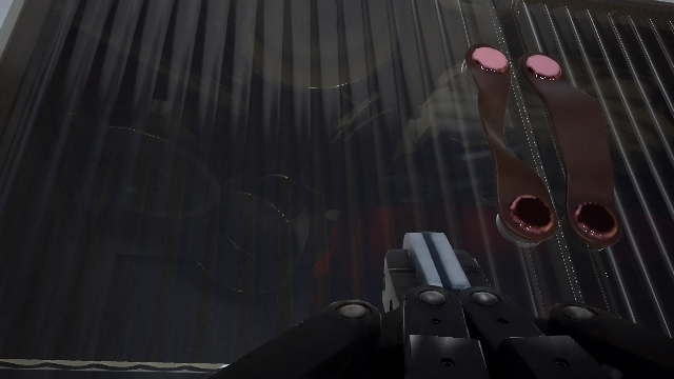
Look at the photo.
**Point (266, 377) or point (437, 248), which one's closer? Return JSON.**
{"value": "point (266, 377)"}

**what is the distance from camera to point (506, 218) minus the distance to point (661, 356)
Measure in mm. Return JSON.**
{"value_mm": 89}

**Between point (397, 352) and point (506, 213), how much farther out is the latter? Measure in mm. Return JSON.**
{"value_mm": 79}

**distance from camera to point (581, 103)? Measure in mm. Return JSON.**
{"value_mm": 219}

